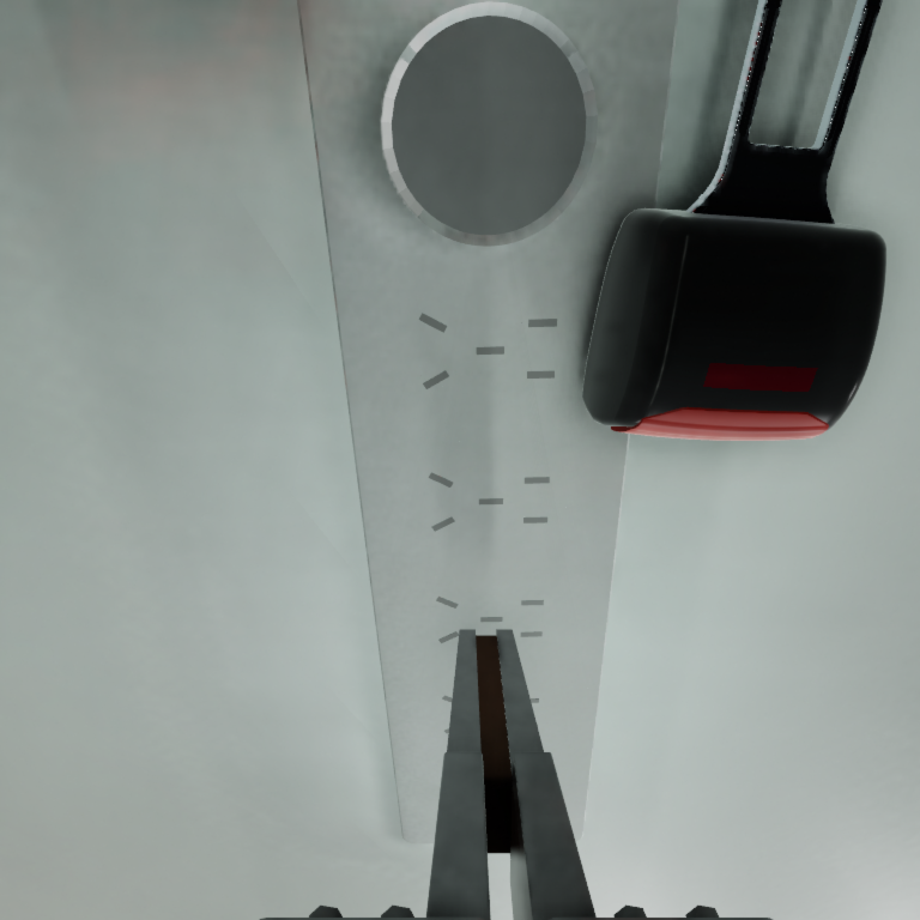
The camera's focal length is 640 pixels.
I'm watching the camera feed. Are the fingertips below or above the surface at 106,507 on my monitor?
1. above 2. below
2
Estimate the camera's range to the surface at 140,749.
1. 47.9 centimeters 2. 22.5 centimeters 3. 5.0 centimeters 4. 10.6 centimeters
2
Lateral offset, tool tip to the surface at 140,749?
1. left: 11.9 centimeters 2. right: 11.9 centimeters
1
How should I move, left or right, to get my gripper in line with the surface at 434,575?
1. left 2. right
1
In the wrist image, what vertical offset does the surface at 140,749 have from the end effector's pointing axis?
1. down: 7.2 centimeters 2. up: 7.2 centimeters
1
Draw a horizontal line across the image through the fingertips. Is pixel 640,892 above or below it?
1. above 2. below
2
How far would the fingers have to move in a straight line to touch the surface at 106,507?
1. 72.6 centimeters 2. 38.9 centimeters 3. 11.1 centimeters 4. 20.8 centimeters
3
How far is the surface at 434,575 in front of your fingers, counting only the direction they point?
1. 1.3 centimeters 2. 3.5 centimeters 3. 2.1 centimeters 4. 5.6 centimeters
2
